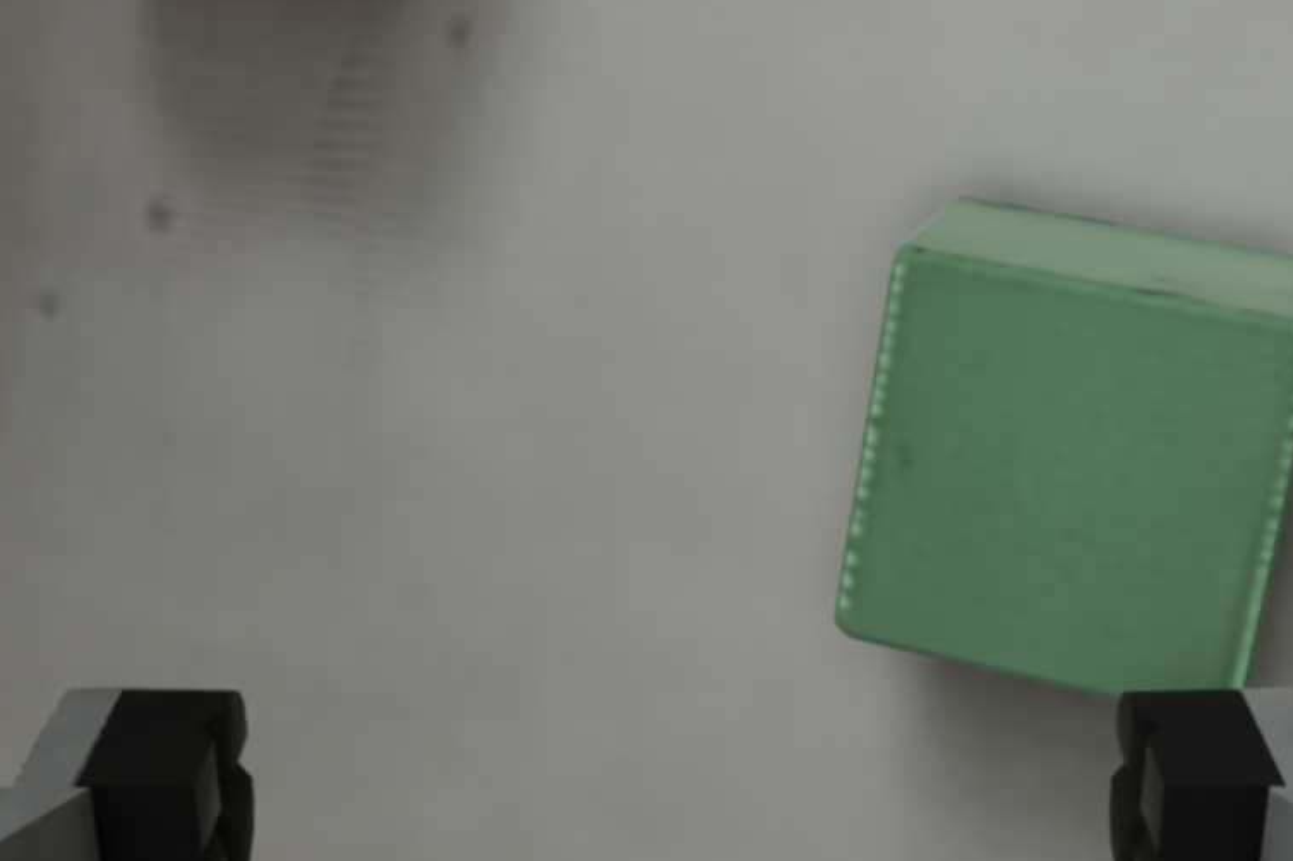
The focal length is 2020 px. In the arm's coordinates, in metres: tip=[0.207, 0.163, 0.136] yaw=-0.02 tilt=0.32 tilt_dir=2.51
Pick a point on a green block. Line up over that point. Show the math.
Green block: pixel (1149, 482)
Spot straight below the gripper: (886, 452)
Offset right in the picture ~ 0.037 m
Offset up in the picture ~ 0.011 m
Picture right, in the arm's axes = (cos(yaw), sin(yaw)) = (cos(-0.02), sin(-0.02)) = (1.000, -0.020)
Picture up, in the arm's axes = (-sin(yaw), cos(yaw)) = (0.020, 1.000)
Move = offset right * picture right + offset up * picture up = 0.037 * (1.000, -0.020) + 0.011 * (0.020, 1.000) = (0.037, 0.010) m
Target = tip + move = (0.207, 0.163) + (0.037, 0.010) = (0.244, 0.173) m
Distance to move = sqrt(0.037**2 + 0.010**2) = 0.038 m
Lined up before the move (within 0.02 m)? 0.038 >= 0.02, so no
